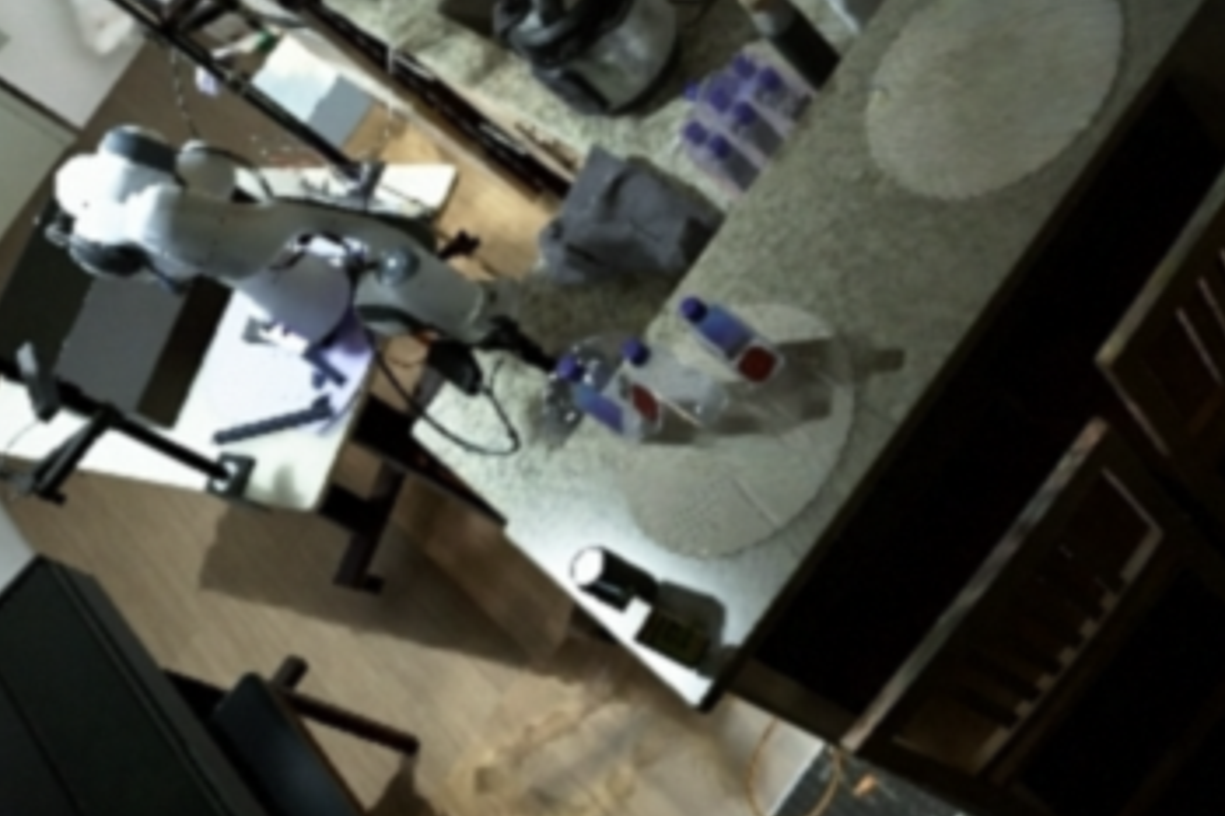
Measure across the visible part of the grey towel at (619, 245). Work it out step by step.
Physical size ≈ 19.8 cm
Edge pixels: (597, 283), (660, 179)
Size in pixels = √((660 - 597)² + (283 - 179)²) = 122 px
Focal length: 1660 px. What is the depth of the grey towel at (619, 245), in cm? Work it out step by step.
Depth = focal length · physical size / size in pixels = 1660 · 19.8 / 122 = 269.4 cm
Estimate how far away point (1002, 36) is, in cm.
229.3
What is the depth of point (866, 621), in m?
2.460
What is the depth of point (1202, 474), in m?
2.245
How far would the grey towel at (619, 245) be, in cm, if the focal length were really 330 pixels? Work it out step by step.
Depth = focal length · physical size / size in pixels = 330 · 19.8 / 122 = 53.6 cm
